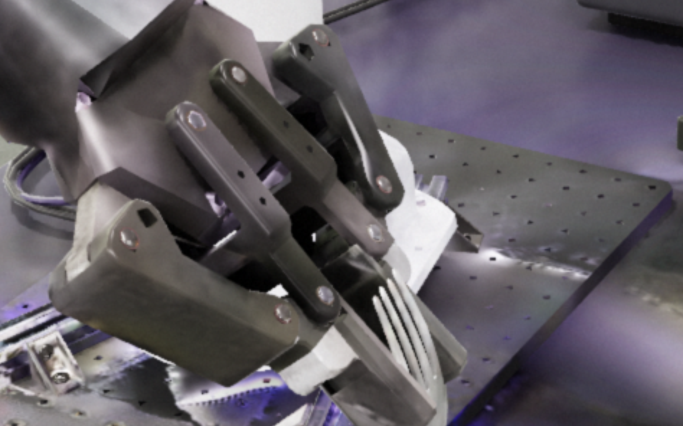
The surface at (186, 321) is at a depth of 50.6 cm.
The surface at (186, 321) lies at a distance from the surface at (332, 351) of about 4.5 cm.
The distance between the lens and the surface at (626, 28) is 159.1 cm.
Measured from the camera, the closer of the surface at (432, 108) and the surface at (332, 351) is the surface at (332, 351).
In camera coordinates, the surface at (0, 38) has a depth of 50.9 cm.
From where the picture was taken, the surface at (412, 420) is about 54.2 cm away.
